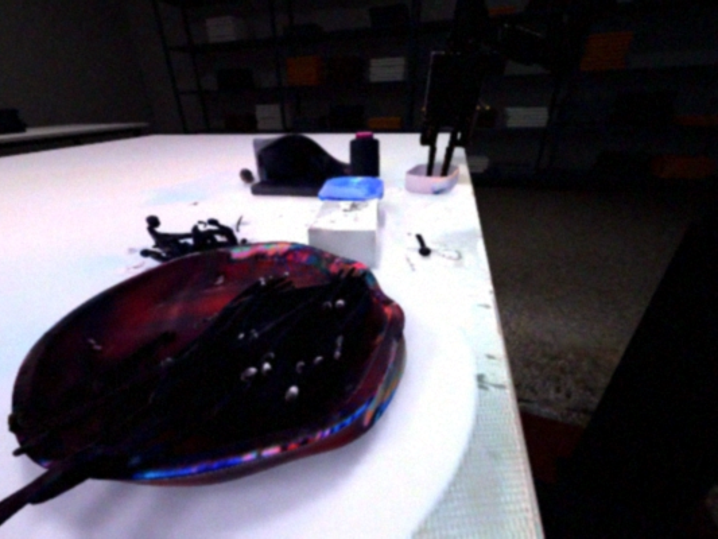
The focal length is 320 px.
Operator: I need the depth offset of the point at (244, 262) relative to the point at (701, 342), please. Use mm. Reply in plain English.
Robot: My estimate is -200 mm.
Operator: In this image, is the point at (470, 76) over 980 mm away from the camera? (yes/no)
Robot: No
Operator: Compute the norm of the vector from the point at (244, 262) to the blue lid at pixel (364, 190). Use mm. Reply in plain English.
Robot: approx 225 mm
